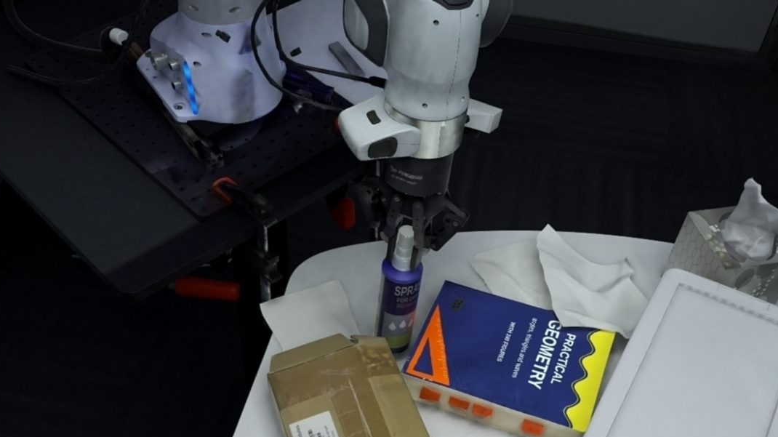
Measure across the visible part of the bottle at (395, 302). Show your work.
Physical size ≈ 5.0 cm
Opposite edges: (377, 300), (416, 306)
Size in pixels = √((416 − 377)² + (306 − 300)²) = 39 px
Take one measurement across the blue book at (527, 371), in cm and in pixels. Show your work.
Physical size ≈ 23.8 cm
Opposite edges: (418, 336), (596, 394)
Size in pixels = √((596 − 418)² + (394 − 336)²) = 187 px
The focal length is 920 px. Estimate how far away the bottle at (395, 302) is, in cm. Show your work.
Distance from the camera = focal length × physical size ÷ size in pixels = 920 × 5.0 ÷ 39 = 117.9 cm
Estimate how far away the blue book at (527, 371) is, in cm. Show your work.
Distance from the camera = focal length × physical size ÷ size in pixels = 920 × 23.8 ÷ 187 = 117.1 cm
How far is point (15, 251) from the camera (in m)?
2.24
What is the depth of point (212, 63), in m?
1.18
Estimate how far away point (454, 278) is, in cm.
132.4
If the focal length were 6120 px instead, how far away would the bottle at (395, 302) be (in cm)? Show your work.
Distance from the camera = focal length × physical size ÷ size in pixels = 6120 × 5.0 ÷ 39 = 784.6 cm
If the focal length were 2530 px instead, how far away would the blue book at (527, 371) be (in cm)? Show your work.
Distance from the camera = focal length × physical size ÷ size in pixels = 2530 × 23.8 ÷ 187 = 322.0 cm
